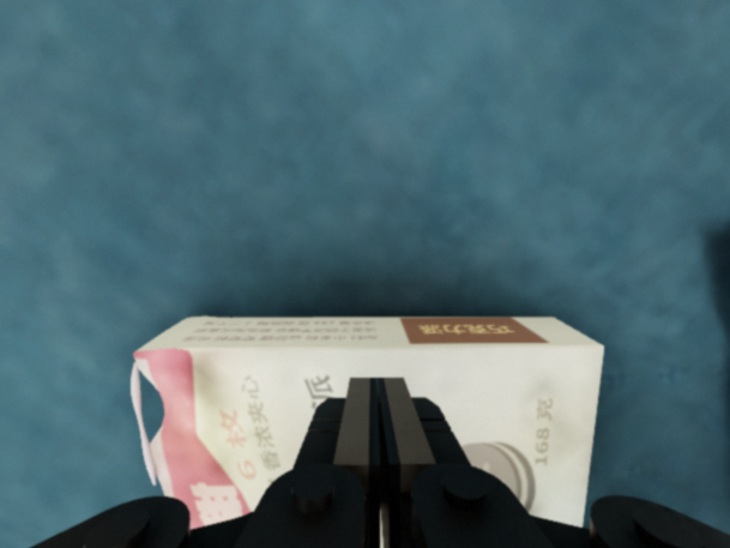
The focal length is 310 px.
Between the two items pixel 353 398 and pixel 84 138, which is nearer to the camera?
pixel 353 398

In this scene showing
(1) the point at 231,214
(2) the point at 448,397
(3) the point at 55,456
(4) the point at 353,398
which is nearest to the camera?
(4) the point at 353,398

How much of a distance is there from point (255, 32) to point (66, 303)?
138 mm

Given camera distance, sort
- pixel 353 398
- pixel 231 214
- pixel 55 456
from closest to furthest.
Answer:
1. pixel 353 398
2. pixel 231 214
3. pixel 55 456

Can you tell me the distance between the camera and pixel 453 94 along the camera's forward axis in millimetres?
119

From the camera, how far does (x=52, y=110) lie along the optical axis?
120 millimetres

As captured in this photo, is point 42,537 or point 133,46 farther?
point 42,537

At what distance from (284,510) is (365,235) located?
0.104 meters

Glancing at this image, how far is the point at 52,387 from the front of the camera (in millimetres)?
141

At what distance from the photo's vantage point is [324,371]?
0.105 meters

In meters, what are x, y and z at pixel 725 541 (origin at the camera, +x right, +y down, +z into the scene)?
(0.035, 0.026, 0.030)

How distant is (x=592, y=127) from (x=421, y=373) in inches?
4.62

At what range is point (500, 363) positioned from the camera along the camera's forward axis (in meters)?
0.105

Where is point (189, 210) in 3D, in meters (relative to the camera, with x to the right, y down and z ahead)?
(-0.072, -0.026, 0.127)

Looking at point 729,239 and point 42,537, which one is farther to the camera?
point 42,537

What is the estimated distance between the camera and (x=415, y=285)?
0.133 meters

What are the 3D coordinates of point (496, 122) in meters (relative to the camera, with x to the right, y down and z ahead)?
(0.052, -0.060, 0.121)

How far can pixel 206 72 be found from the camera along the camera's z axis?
0.118m

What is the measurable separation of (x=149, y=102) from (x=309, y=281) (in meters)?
0.093

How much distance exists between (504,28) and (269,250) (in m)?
0.125

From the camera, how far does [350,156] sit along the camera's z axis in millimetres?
123

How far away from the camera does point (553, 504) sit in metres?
0.115

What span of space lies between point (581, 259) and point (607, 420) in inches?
3.10
